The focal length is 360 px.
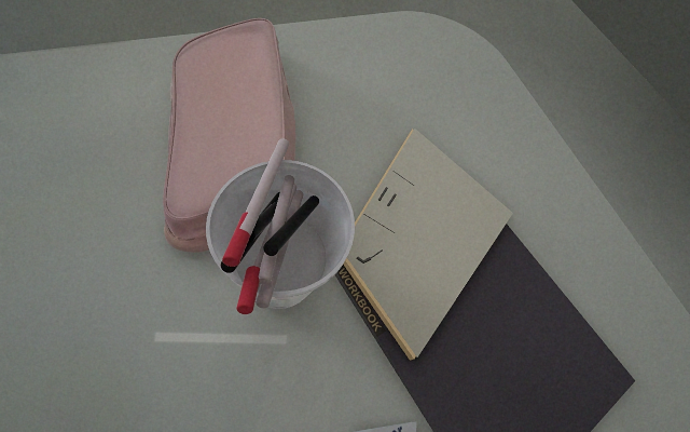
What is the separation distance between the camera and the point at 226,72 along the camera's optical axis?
0.362 m

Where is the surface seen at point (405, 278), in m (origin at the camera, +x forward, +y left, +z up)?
(0.327, -0.056, -0.056)

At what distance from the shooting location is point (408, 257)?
0.336 metres

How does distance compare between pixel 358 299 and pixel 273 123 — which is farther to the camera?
pixel 273 123

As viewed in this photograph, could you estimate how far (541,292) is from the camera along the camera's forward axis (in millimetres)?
357

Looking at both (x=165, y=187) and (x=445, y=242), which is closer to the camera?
(x=165, y=187)

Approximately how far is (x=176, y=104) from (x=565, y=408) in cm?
44.9

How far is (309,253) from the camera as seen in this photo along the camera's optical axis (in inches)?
11.36

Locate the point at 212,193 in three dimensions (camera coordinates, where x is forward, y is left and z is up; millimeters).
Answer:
(304, 112, 19)

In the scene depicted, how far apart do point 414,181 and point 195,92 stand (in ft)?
0.774

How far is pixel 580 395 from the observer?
31.8 centimetres

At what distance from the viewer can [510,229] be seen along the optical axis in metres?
0.383

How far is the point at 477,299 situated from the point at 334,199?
7.47 inches

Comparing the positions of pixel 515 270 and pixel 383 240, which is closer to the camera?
pixel 383 240

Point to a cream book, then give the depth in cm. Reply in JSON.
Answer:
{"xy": [394, 233], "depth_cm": 34.5}

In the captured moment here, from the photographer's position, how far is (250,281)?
18.2cm

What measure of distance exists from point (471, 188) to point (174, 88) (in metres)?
0.319

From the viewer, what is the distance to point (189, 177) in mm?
308

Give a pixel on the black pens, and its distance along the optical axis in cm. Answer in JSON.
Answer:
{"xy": [285, 233], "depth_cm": 19.7}
